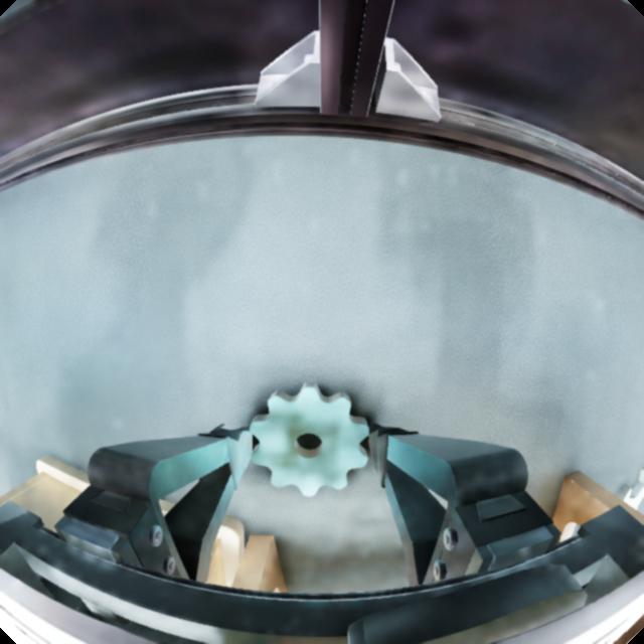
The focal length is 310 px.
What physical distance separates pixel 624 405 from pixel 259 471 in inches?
9.44

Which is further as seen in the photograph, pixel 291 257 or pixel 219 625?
pixel 291 257

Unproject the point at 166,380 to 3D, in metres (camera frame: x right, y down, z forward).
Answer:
(-0.075, 0.028, 0.133)

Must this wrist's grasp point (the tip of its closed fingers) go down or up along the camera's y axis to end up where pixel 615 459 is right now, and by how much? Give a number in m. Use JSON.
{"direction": "down", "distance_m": 0.051}

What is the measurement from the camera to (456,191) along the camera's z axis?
0.420 feet

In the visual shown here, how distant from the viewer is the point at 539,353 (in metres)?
0.131

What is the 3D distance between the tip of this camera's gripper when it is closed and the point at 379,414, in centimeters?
3.3

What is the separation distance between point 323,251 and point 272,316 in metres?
0.036

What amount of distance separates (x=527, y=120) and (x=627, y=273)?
0.119m

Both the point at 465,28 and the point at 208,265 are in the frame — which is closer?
the point at 465,28

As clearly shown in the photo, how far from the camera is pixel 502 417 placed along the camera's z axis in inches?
5.21

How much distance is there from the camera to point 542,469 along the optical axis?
13.4 cm

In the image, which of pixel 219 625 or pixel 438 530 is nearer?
pixel 219 625

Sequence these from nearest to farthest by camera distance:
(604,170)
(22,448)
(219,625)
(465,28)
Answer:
(219,625) < (465,28) < (604,170) < (22,448)

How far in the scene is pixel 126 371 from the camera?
13.3 centimetres

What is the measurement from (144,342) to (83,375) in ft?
0.168

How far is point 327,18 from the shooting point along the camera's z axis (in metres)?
0.056

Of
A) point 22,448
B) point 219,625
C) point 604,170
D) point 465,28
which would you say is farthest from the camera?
point 22,448

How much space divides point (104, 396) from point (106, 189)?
0.114 m

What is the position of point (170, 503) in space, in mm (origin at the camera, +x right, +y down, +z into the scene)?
(-83, 100, 133)

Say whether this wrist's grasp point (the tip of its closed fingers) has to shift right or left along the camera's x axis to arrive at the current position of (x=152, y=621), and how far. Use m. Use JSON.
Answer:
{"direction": "left", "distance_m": 0.023}

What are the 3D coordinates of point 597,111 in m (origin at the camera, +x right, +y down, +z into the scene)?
(0.137, -0.105, 0.081)

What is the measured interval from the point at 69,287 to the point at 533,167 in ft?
0.863

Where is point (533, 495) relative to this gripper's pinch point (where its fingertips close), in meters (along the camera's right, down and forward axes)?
(0.135, 0.056, 0.003)

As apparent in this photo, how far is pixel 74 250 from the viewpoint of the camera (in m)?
0.131

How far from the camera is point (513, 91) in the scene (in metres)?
0.096

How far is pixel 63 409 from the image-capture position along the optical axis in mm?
134
